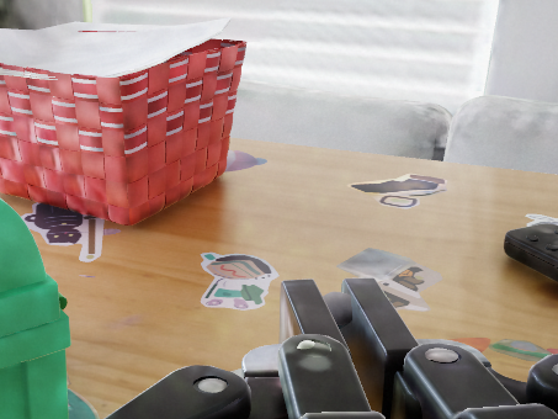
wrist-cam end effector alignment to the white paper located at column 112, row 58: 6.8 cm left; 2.4 cm up
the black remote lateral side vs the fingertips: Right
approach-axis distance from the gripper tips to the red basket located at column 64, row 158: 29.0 cm
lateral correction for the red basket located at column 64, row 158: Left
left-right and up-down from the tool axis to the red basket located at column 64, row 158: 9.5 cm left; 2.8 cm down
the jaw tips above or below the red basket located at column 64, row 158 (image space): Below
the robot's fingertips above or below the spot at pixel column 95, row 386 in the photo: Above
